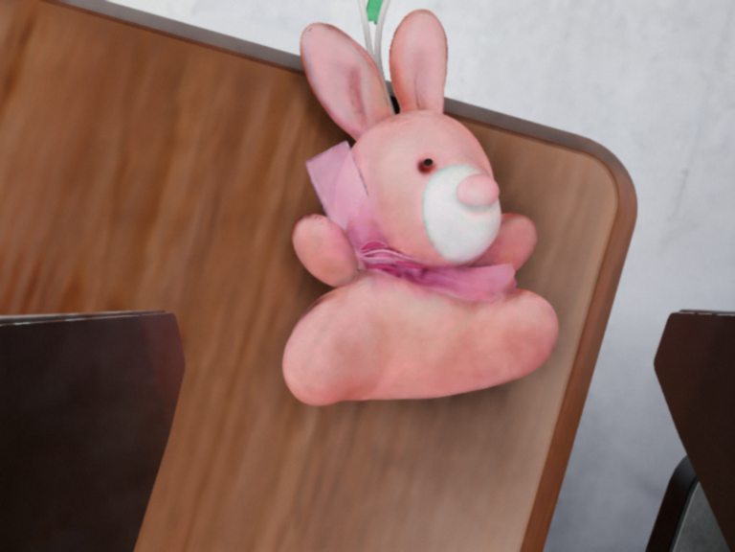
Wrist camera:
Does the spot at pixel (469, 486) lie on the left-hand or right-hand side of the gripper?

Measured against the claw, the spot at pixel (469, 486) lies right.

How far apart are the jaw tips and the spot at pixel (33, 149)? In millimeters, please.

The gap from the gripper tips to the spot at pixel (33, 149) is around 115 millimetres.

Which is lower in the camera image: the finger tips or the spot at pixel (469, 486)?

The spot at pixel (469, 486) is lower in the camera image.

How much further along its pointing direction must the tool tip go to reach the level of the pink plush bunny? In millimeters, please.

The fingertips would draw level with the pink plush bunny after a forward move of 36 millimetres.

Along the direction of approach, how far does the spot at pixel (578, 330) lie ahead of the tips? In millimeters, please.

Along the gripper's pointing direction, the spot at pixel (578, 330) lies ahead of the fingertips by 45 millimetres.

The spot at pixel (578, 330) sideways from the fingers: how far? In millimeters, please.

Measured left/right from the fingertips, the spot at pixel (578, 330) sits 41 millimetres right.

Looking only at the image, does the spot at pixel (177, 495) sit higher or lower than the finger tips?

The spot at pixel (177, 495) is lower in the image.

